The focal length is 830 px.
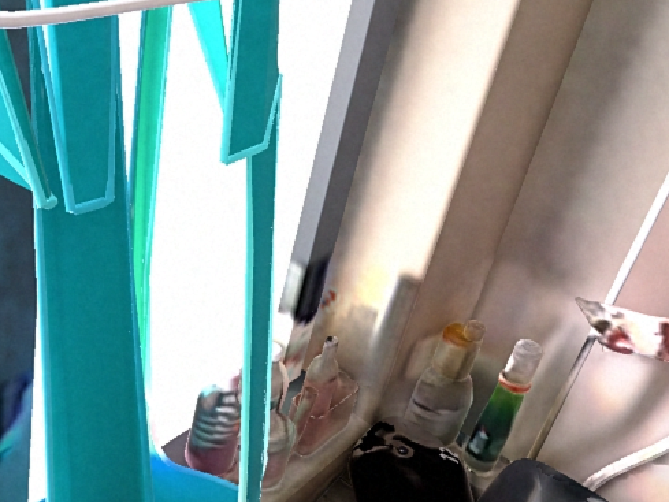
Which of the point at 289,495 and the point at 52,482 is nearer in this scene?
the point at 52,482

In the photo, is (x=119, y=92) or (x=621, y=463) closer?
(x=119, y=92)

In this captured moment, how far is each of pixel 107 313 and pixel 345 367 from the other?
2.352ft

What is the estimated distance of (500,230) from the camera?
116.1 cm

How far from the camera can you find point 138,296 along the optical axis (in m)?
0.62

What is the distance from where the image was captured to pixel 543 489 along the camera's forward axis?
1097 mm

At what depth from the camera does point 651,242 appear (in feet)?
3.30

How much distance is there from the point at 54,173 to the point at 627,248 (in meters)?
0.85

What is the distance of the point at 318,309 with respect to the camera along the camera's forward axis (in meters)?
1.13

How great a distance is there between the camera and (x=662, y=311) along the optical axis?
40.23 inches

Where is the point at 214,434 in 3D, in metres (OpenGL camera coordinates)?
(-0.137, -0.208, -0.925)

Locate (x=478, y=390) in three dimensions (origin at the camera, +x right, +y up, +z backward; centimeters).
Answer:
(21.4, -21.2, -128.7)

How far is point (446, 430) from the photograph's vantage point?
1.19 metres

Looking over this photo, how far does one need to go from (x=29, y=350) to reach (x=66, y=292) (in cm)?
27.0

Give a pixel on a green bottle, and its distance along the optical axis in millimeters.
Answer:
(480, 447), 1163 millimeters

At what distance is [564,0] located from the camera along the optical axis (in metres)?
0.95

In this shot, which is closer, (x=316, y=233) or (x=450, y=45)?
(x=450, y=45)

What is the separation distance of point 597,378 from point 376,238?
1.103 ft
